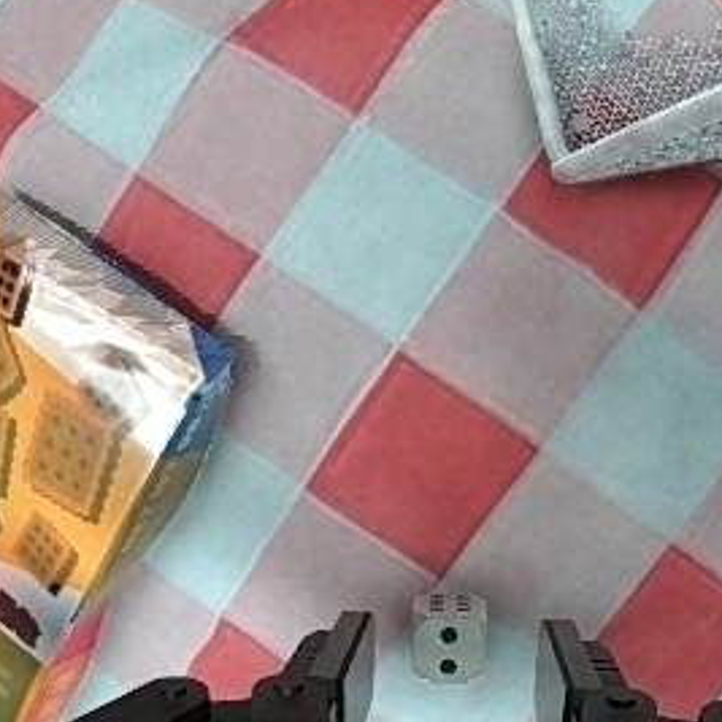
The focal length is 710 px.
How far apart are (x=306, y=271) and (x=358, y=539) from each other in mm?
66

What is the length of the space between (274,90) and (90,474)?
10.0 centimetres

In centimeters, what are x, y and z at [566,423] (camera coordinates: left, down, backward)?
(-4.8, 1.4, -16.2)

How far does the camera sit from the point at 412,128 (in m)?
0.16

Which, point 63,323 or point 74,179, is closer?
point 63,323

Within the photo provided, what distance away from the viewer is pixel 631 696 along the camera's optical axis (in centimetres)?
9.8

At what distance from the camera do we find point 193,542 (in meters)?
0.17

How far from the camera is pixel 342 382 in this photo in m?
0.17

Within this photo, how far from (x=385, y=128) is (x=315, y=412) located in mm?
70

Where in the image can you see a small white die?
[458,647]

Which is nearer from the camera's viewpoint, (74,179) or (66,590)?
(66,590)

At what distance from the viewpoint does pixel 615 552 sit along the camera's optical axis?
0.528 ft

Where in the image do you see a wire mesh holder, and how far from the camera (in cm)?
[653,139], 12.3 cm

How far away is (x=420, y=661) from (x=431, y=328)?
0.251 feet

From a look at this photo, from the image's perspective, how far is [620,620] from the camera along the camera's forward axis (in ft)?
0.52

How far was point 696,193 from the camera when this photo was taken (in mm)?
157

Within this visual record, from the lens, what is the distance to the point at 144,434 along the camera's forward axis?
0.15 metres

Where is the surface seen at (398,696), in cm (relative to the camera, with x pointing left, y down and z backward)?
(-0.9, 8.5, -16.8)
